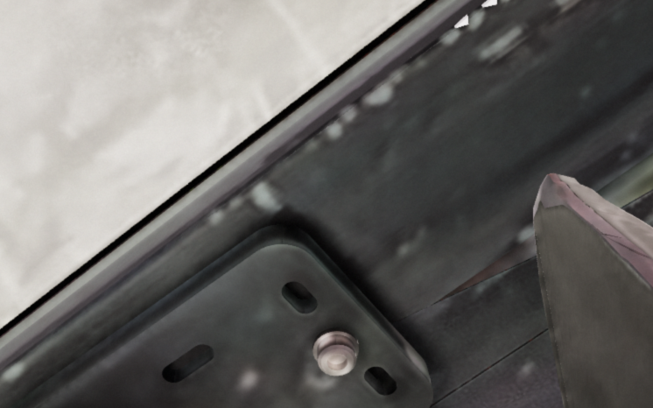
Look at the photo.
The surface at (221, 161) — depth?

~33.0 centimeters

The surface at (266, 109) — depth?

~24.3 centimeters

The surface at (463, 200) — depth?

~25.6 centimeters

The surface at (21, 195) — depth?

~24.9 centimeters

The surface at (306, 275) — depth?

~24.8 centimeters

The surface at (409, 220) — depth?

~25.8 centimeters

